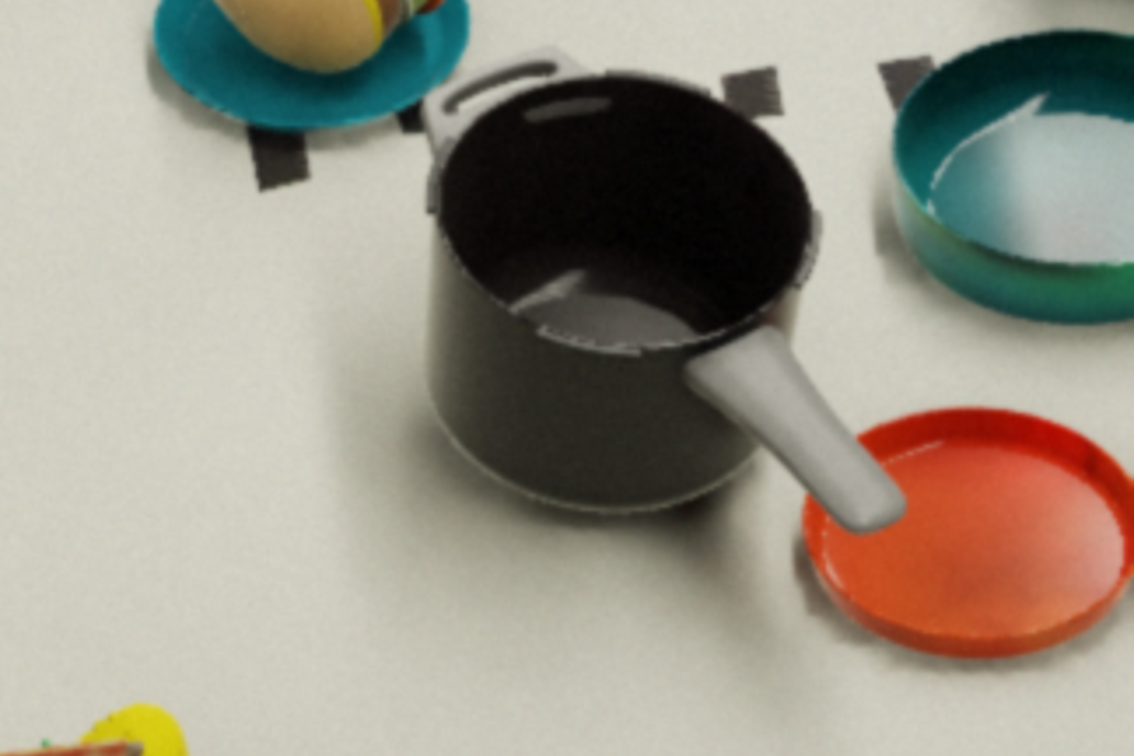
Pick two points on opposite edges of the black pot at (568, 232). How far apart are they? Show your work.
Real size ~ 13.0 cm
Edge pixels: (663, 74), (663, 507)
Size in the image = 507 - 74 = 433 px
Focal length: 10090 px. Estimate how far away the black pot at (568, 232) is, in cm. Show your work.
Depth = focal length * real size / size in the image = 10090 * 13.0 / 433 = 302.9 cm
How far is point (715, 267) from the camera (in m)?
3.038
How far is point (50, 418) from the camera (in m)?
3.039
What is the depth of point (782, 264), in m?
3.001
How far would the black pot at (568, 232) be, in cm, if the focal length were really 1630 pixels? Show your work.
Depth = focal length * real size / size in the image = 1630 * 13.0 / 433 = 48.9 cm
